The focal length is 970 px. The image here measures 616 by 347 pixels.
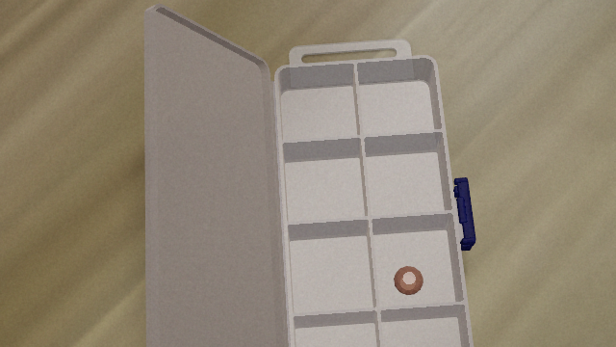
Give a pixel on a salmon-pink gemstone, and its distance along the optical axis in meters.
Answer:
(413,277), 0.364 meters

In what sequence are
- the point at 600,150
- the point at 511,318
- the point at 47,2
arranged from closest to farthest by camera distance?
the point at 511,318 < the point at 600,150 < the point at 47,2

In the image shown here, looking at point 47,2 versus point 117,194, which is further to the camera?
point 47,2

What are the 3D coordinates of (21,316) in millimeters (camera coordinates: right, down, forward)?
(-109, 54, 371)

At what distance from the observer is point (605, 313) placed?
0.365 metres

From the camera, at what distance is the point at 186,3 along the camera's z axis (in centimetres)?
41.8

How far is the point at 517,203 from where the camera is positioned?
15.03 inches

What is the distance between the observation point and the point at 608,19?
0.410 meters

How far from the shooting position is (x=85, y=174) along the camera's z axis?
39.1 centimetres

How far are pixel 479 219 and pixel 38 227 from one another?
6.82 inches

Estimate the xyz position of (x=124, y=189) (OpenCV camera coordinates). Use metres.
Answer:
(-0.073, 0.006, 0.388)

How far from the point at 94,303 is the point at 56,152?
0.066m

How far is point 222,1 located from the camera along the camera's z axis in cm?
41.8

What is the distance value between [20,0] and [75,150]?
0.077 m

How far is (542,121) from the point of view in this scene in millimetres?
394

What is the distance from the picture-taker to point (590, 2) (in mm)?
413

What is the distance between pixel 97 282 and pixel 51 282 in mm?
18

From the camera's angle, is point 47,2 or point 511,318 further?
point 47,2
